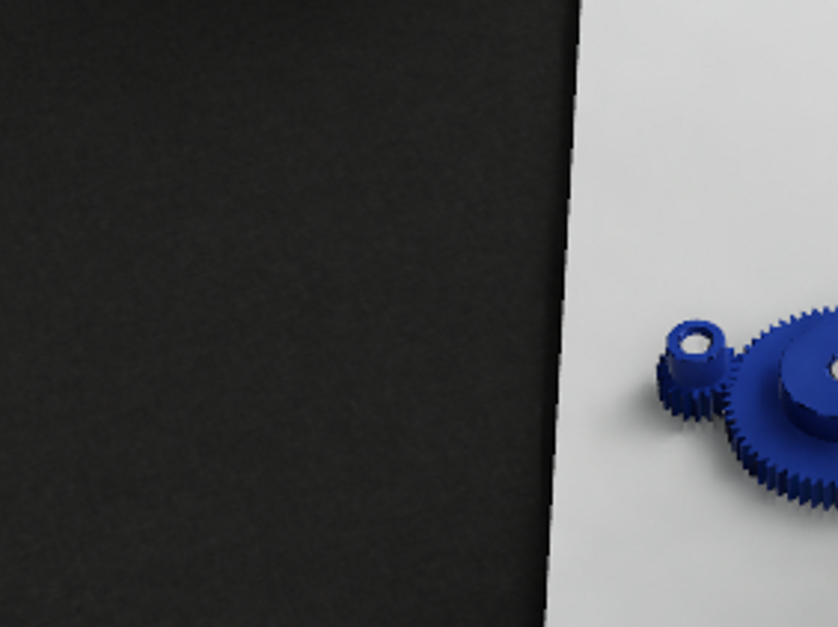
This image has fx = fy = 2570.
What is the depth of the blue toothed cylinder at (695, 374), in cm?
67.6
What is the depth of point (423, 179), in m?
0.76
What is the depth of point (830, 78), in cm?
76.5
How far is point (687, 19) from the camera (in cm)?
78.9
